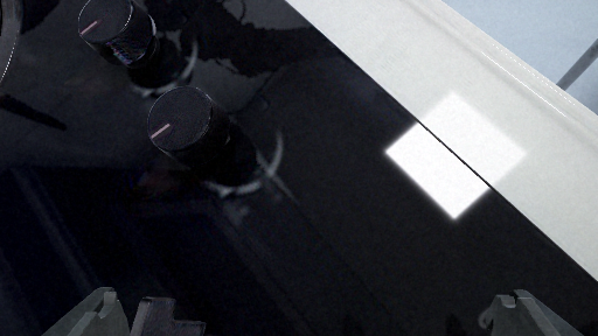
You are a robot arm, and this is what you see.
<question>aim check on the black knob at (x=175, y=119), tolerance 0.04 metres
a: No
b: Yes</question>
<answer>a</answer>
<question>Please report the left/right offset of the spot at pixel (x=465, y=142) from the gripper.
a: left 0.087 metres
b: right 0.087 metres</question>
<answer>b</answer>
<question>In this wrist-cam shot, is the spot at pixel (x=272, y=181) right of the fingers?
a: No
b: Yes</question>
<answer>a</answer>
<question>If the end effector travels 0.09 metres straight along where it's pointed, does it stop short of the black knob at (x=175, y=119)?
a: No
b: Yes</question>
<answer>b</answer>
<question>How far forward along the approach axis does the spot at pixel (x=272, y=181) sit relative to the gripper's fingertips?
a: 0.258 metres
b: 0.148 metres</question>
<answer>b</answer>
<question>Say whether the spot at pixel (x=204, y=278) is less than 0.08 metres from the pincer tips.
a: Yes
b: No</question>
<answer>b</answer>
